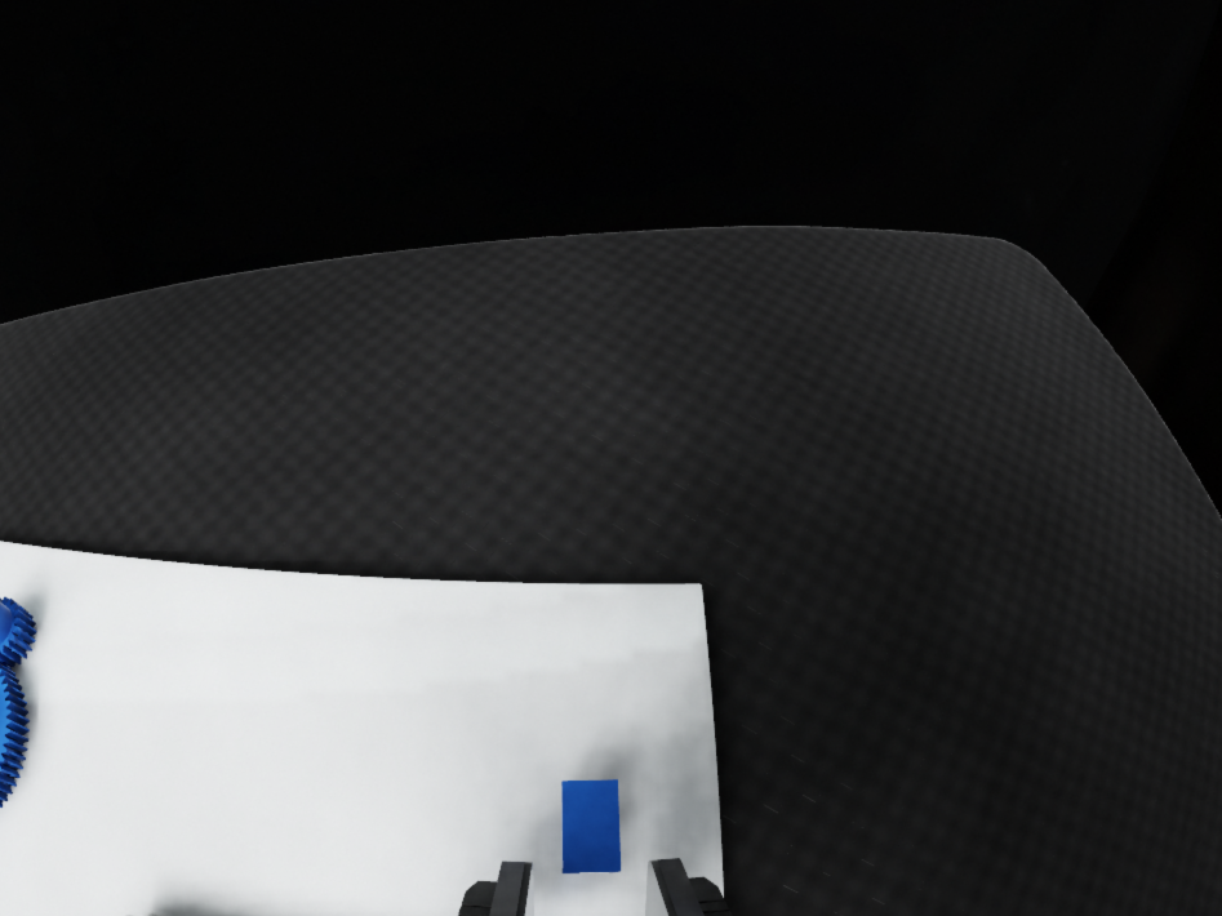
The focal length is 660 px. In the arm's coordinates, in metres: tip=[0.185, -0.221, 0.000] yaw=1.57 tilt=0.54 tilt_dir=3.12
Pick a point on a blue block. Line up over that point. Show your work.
Blue block: pixel (580, 806)
Spot straight below the gripper: (587, 906)
Offset right in the image ~ -0.003 m
Offset up in the image ~ 0.024 m
Image right, in the arm's axes = (cos(yaw), sin(yaw)) = (cos(1.57), sin(1.57)) = (0.001, 1.000)
Image up, in the arm's axes = (-sin(yaw), cos(yaw)) = (-1.000, 0.001)
Move = offset right * image right + offset up * image up = -0.003 * (0.001, 1.000) + 0.024 * (-1.000, 0.001) = (-0.024, -0.003) m
New position = tip + move = (0.185, -0.221) + (-0.024, -0.003) = (0.161, -0.224) m
Length of the move = sqrt((-0.024)**2 + (-0.003)**2) = 0.024 m
Lined up before the move (within 0.02 m)? 0.024 >= 0.02, so no
